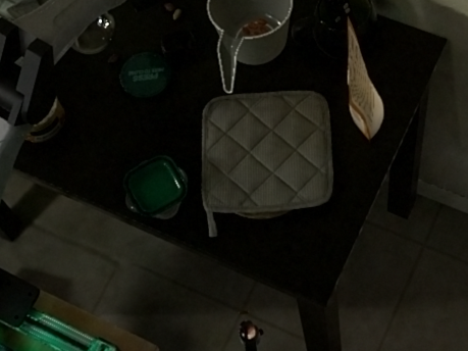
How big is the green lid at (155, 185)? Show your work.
Actual span: about 9.0 cm
Edges: (130, 199), (180, 172)
Span in pixels = sqrt((180 - 130)^2 + (199 - 172)^2) = 57 px
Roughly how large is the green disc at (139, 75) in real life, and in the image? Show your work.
Actual span: about 8.9 cm
Edges: (120, 75), (172, 75)
Span in pixels = 172 - 120 = 52 px
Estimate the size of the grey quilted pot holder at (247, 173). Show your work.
Actual span: about 21.0 cm
Edges: (202, 166), (332, 158)
Span in pixels = sqrt((332 - 202)^2 + (166 - 158)^2) = 130 px
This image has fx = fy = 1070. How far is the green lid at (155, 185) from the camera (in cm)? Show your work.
Distance from the camera = focal length * actual span / span in pixels = 1070 * 9.0 / 57 = 168.9 cm
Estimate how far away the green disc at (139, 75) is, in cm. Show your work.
Distance from the camera = focal length * actual span / span in pixels = 1070 * 8.9 / 52 = 183.1 cm
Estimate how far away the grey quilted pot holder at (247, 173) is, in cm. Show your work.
Distance from the camera = focal length * actual span / span in pixels = 1070 * 21.0 / 130 = 172.8 cm
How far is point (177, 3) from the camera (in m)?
1.881
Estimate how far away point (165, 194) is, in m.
1.703
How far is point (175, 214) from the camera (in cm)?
172.8
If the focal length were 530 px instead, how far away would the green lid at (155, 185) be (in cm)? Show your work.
Distance from the camera = focal length * actual span / span in pixels = 530 * 9.0 / 57 = 83.7 cm
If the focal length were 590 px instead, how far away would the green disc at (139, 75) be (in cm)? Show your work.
Distance from the camera = focal length * actual span / span in pixels = 590 * 8.9 / 52 = 101.0 cm
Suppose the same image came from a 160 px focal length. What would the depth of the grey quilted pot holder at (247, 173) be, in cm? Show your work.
Distance from the camera = focal length * actual span / span in pixels = 160 * 21.0 / 130 = 25.8 cm
